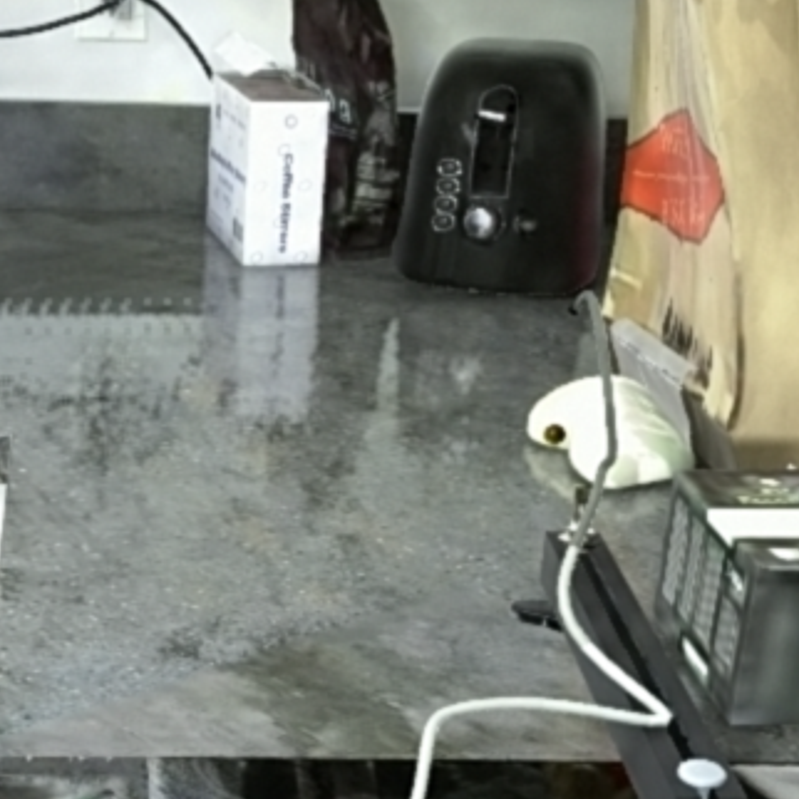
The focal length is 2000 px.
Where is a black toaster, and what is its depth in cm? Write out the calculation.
Location: (509, 125)
Edges: (412, 156), (605, 173)
Size in the image = sqrt((605 - 412)^2 + (173 - 156)^2) = 194 px
True size: about 17.0 cm
Distance from the camera = focal length * true size / size in the image = 2000 * 17.0 / 194 = 175.3 cm
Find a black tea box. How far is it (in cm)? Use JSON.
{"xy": [755, 564], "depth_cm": 96.2}
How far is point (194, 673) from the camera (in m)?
1.029
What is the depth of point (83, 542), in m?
1.180
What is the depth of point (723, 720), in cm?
100.3
